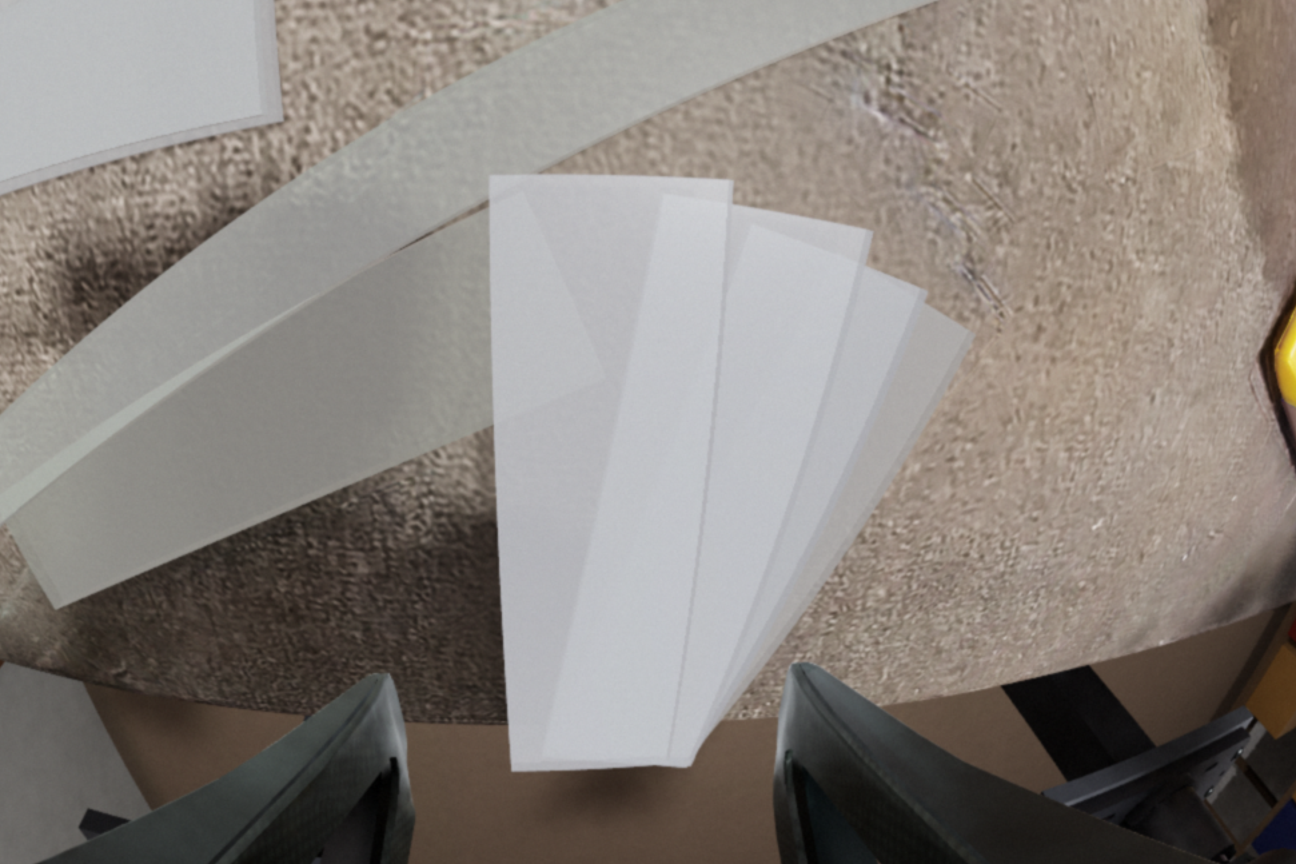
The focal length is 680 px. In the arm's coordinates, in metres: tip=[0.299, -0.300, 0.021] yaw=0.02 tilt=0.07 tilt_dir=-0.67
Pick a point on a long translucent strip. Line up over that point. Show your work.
Long translucent strip: pixel (434, 171)
Where the gripper would land: (567, 517)
Error right in the image: about -0.022 m
Error up in the image: about 0.068 m
Image right, in the arm's axes = (cos(yaw), sin(yaw)) = (cos(0.02), sin(0.02)) = (1.000, 0.020)
Image up, in the arm's axes = (-sin(yaw), cos(yaw)) = (-0.020, 1.000)
Move = error right * image right + error up * image up = -0.022 * (1.000, 0.020) + 0.068 * (-0.020, 1.000) = (-0.023, 0.068) m
New position = tip + move = (0.299, -0.300) + (-0.023, 0.068) = (0.276, -0.232) m
Length of the move = sqrt((-0.023)^2 + 0.068^2) = 0.072 m
Lined up already (within 0.02 m)? 0.072 >= 0.02, so no
